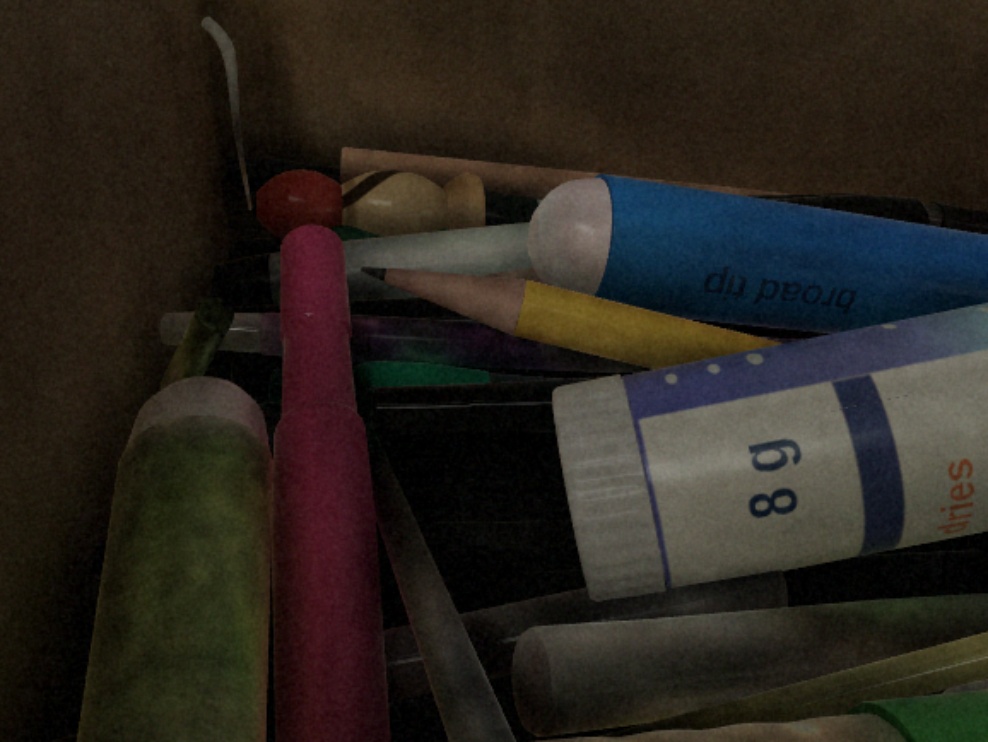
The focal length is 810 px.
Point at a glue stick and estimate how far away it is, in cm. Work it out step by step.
Location: (751, 424)
Endpoints: (882, 323), (926, 543)
Size in the image = √((926 − 882)² + (543 − 323)²) = 224 px
Physical size ≈ 2.2 cm
Depth = focal length × physical size / size in the image = 810 × 2.2 / 224 = 8.0 cm
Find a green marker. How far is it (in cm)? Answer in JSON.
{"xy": [175, 539], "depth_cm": 7.1}
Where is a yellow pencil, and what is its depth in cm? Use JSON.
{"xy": [660, 349], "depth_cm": 9.3}
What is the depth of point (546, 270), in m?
0.105
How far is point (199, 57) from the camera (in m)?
0.149
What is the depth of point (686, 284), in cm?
10.5
